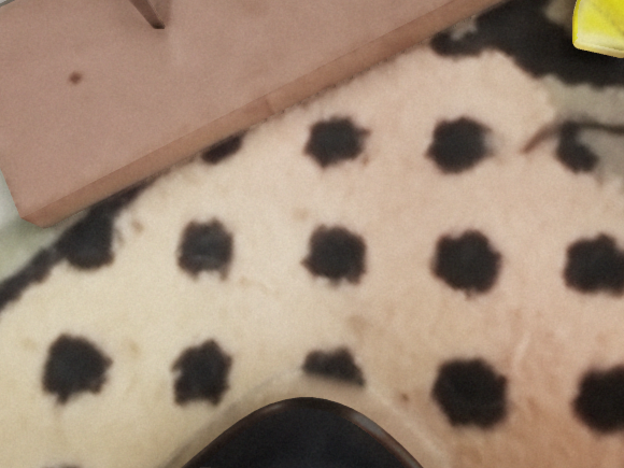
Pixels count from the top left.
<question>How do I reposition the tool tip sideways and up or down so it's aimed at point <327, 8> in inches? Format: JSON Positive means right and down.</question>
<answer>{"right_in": 0.0, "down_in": -1.6}</answer>
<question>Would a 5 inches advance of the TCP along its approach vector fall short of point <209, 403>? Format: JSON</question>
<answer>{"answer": false}</answer>
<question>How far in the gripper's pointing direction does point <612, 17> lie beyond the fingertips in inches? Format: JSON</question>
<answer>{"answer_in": 4.6}</answer>
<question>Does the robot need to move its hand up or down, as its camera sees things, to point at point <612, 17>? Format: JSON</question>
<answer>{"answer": "up"}</answer>
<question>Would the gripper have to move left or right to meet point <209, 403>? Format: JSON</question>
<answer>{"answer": "left"}</answer>
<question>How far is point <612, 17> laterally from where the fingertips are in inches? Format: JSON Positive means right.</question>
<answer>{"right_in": 2.7}</answer>
